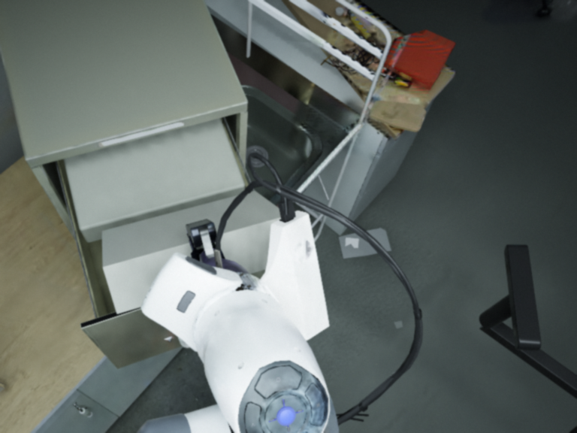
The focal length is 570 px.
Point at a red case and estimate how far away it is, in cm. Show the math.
Position in the image: (415, 56)
Endpoints: (393, 41), (443, 66)
Apparent span = √((443 − 393)² + (66 − 41)²) = 56 px
True span ≈ 20.4 cm
Depth = focal length × true span / apparent span = 570 × 20.4 / 56 = 207.6 cm
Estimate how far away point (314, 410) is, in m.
0.417
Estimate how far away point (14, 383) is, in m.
1.495
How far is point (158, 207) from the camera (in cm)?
100.5
